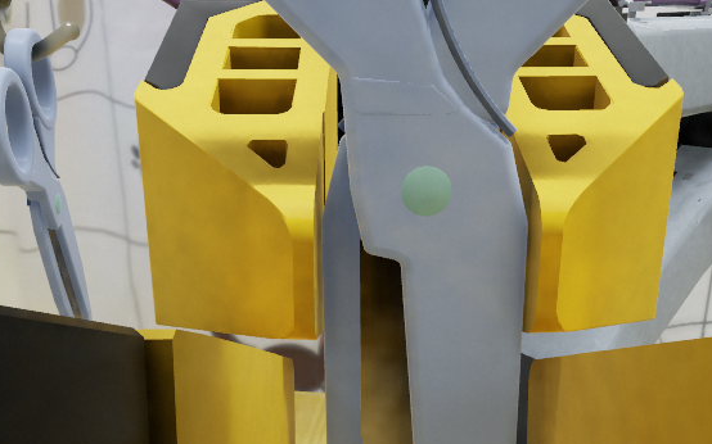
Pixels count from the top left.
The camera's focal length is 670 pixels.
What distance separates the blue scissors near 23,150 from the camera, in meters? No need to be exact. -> Looking through the camera, the blue scissors near 23,150 is about 0.22 m away.
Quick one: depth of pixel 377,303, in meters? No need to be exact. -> From the lens, pixel 377,303 is about 0.08 m away.
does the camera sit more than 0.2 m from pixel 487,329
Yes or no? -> No
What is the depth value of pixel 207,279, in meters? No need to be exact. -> The z-distance from the camera to pixel 207,279 is 0.08 m.
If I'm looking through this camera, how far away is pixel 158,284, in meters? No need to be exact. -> Looking through the camera, pixel 158,284 is about 0.09 m away.
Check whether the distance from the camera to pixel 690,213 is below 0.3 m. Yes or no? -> No
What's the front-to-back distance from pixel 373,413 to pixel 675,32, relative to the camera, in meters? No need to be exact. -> The depth gap between pixel 373,413 and the farther pixel 675,32 is 0.25 m.
